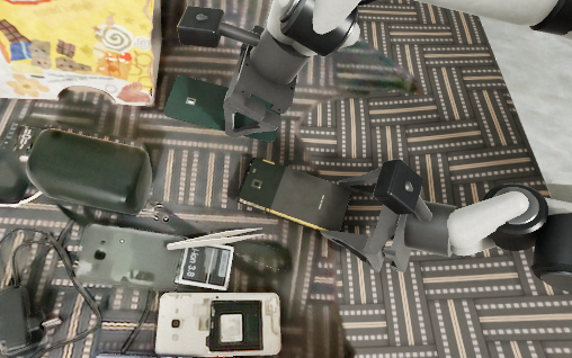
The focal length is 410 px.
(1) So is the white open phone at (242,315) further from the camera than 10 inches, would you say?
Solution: Yes
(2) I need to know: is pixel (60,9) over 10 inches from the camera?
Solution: Yes
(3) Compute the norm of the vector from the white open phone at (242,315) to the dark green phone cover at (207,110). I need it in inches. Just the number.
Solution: 10.2
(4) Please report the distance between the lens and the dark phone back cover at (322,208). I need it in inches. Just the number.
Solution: 20.7
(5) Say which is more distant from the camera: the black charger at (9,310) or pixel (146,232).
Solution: pixel (146,232)
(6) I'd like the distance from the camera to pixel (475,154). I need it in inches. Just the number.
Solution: 22.8
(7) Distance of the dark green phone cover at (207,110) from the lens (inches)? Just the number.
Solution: 20.4
